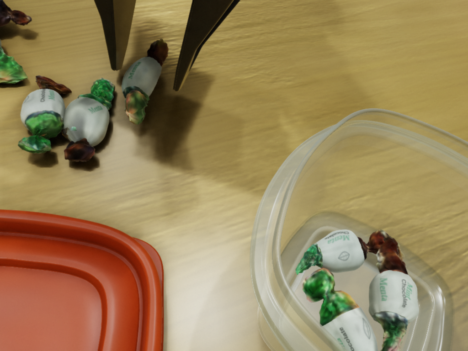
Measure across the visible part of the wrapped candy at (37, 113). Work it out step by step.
True span ≈ 2.0 cm
Edges: (21, 110), (63, 120)
Span in pixels = √((63 - 21)² + (120 - 110)²) = 43 px
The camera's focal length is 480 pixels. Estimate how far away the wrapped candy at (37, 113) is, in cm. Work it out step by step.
Distance from the camera = focal length × true span / span in pixels = 480 × 2.0 / 43 = 22.3 cm
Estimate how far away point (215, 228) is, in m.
0.235
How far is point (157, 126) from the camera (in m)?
0.263
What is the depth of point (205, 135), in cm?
26.7
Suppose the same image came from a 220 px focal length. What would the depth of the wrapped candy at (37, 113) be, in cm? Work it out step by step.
Distance from the camera = focal length × true span / span in pixels = 220 × 2.0 / 43 = 10.2 cm
